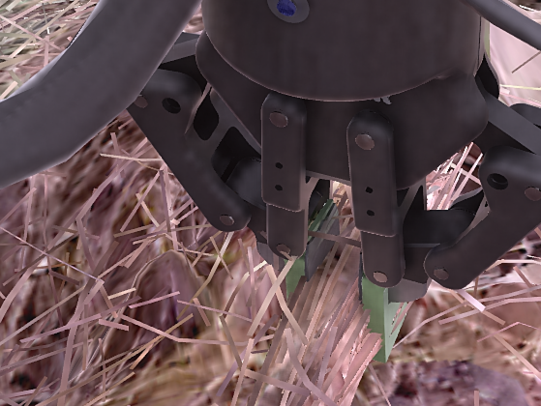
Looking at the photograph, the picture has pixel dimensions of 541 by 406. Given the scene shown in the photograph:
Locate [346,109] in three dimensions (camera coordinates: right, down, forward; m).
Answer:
(0.021, -0.025, 0.429)

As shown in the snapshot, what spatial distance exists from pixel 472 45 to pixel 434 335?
212mm

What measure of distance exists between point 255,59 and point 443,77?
5.0cm

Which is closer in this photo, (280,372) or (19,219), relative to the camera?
(280,372)

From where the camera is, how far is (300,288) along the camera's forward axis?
0.481 meters

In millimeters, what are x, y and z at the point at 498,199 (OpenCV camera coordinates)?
(61, -1, 427)

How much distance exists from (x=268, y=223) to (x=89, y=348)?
17.7 cm

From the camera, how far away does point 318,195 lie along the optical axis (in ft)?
1.589

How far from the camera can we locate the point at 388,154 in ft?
1.400

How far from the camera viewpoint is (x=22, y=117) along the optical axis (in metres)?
0.376

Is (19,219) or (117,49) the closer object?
(117,49)

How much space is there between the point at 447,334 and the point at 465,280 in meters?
0.144

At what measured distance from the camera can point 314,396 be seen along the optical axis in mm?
458

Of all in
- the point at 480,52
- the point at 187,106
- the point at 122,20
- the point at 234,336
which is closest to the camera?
the point at 122,20

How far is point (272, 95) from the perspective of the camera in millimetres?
431

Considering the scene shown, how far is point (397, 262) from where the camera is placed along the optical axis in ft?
1.510

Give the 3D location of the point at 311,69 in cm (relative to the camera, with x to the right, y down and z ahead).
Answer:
(1.0, -3.3, 38.6)

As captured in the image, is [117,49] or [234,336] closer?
[117,49]

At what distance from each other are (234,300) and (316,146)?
0.501 ft

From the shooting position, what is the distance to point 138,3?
0.368 m

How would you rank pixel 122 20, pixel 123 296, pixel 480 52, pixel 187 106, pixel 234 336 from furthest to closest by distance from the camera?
pixel 123 296, pixel 234 336, pixel 187 106, pixel 480 52, pixel 122 20

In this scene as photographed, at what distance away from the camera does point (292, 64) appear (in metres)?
0.387

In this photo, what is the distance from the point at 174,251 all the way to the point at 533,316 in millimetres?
137
